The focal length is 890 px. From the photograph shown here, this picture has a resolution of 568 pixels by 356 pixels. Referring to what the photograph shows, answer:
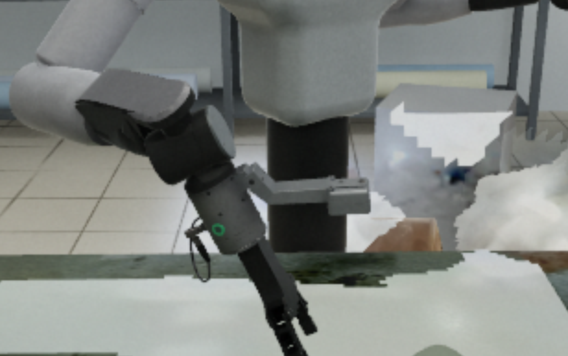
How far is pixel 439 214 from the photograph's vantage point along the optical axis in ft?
9.538

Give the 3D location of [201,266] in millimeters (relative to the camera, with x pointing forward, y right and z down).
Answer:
(1310, -122, 131)

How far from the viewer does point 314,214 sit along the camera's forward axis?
1.386 metres

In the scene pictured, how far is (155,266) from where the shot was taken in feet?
4.304

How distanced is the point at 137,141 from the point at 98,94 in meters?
0.069

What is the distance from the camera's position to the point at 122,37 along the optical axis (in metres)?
1.151

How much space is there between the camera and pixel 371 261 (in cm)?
132.3

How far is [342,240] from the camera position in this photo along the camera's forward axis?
1434 millimetres

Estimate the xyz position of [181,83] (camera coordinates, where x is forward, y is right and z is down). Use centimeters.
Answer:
(88.0, -10.1, -9.2)

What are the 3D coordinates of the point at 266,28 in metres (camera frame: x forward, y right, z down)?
(1.275, -0.025, -0.211)

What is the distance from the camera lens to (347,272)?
1288 millimetres

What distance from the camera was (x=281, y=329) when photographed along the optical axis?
92.6 cm

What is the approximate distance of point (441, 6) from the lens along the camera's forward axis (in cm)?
159.1
